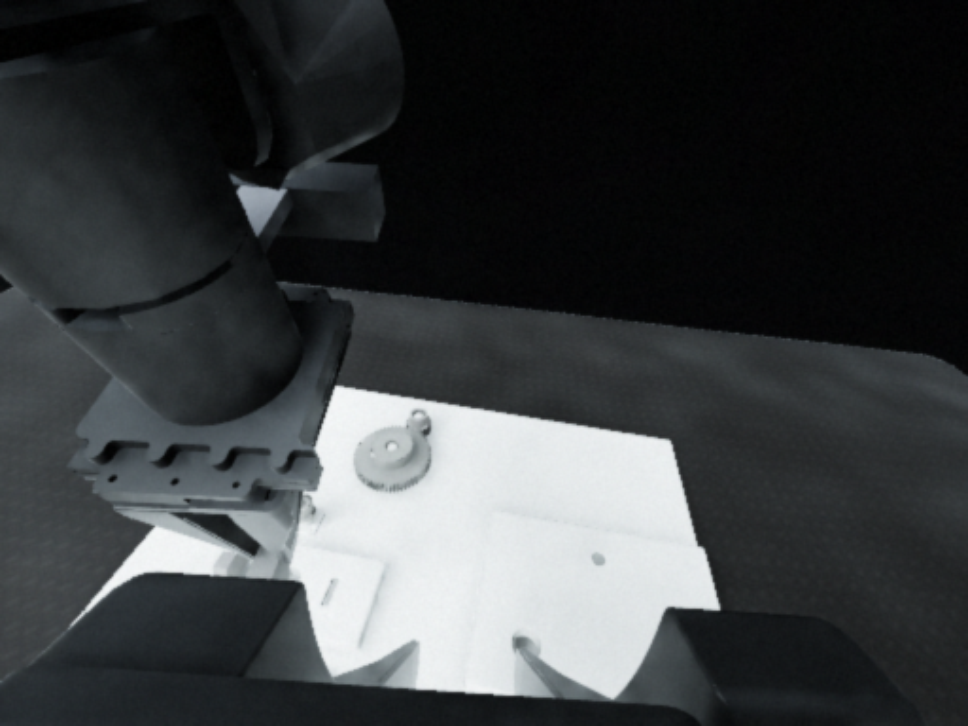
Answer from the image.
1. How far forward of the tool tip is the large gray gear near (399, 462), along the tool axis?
Approximately 18.4 cm.
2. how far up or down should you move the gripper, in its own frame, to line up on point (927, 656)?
Down 12.0 cm.
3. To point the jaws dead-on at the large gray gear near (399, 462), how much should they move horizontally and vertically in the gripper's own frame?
Left 6.3 cm / down 3.2 cm.
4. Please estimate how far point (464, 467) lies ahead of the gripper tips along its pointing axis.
Approximately 20.3 cm.
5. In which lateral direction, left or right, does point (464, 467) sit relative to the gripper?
Left.
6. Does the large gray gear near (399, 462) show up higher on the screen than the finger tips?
Yes.
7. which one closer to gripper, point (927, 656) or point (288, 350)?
Point (288, 350).
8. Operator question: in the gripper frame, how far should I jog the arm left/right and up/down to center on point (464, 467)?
Left 1.4 cm / down 4.7 cm.
